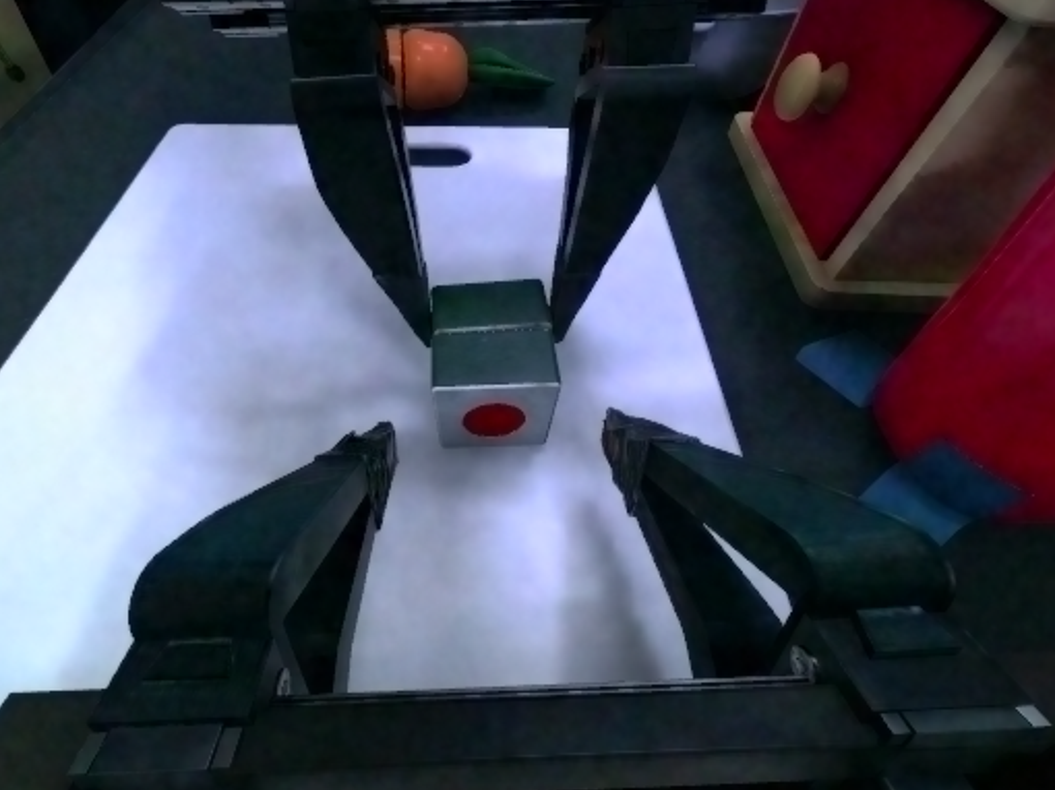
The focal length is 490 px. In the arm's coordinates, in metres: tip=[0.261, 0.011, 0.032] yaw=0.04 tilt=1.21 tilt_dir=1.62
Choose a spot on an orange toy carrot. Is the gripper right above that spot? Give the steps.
Orange toy carrot: at (437, 65)
Going straight down, the gripper lands at: (498, 460)
Error right in the picture ≈ -0.021 m
Error up in the picture ≈ 0.244 m
Picture right, in the arm's axes = (cos(yaw), sin(yaw)) = (cos(0.04), sin(0.04)) = (0.999, 0.040)
Picture up, in the arm's axes = (-sin(yaw), cos(yaw)) = (-0.040, 0.999)
Move = error right × picture right + error up × picture up = -0.021 × (0.999, 0.040) + 0.244 × (-0.040, 0.999) = (-0.031, 0.243) m
Target = tip + move = (0.261, 0.011) + (-0.031, 0.243) = (0.230, 0.254) m
Distance to move = √((-0.031)² + 0.243²) = 0.245 m
Lined up (within 0.02 m)? 0.245 ≥ 0.02, so no
